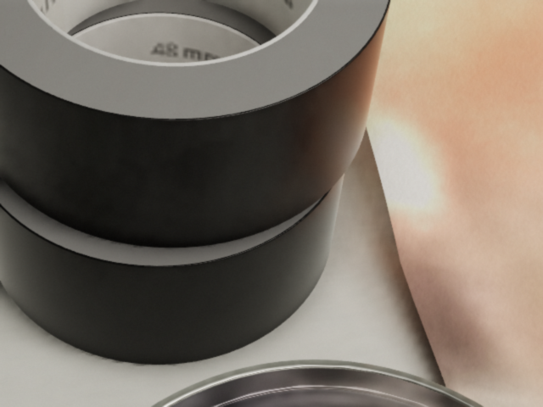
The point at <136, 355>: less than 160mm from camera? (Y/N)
N
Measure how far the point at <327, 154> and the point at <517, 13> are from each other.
The distance of the point at <327, 154> from the point at <517, 13> is about 102mm.
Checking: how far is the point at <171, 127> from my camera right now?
The distance between the lens and the point at <171, 127> is 266mm.
